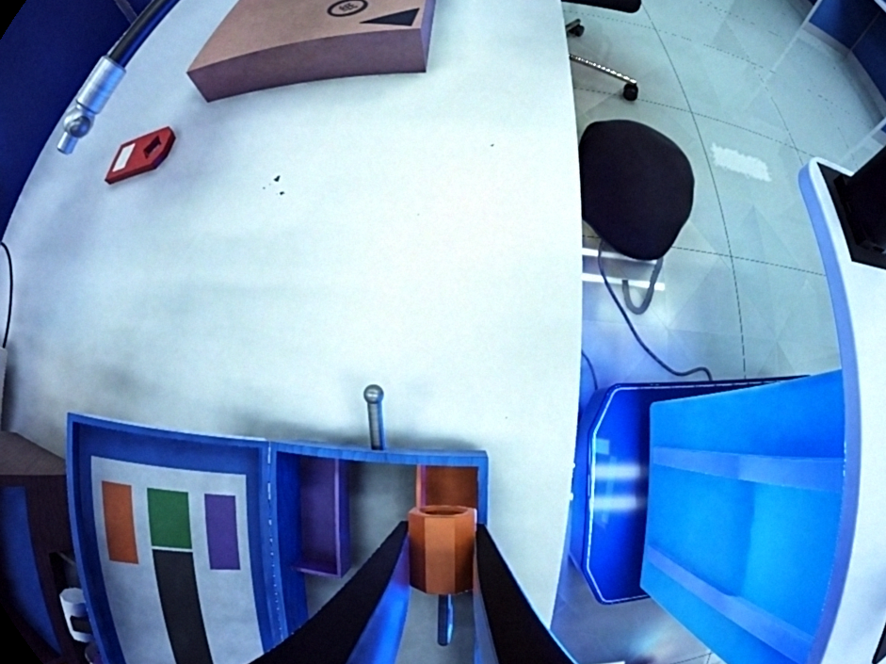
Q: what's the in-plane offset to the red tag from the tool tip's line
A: left by 0.241 m and up by 0.151 m
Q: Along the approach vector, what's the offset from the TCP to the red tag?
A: 0.129 m
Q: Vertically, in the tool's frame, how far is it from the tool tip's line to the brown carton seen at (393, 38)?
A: up by 0.186 m
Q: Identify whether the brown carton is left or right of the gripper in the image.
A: left
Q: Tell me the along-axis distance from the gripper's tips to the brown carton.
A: 0.125 m
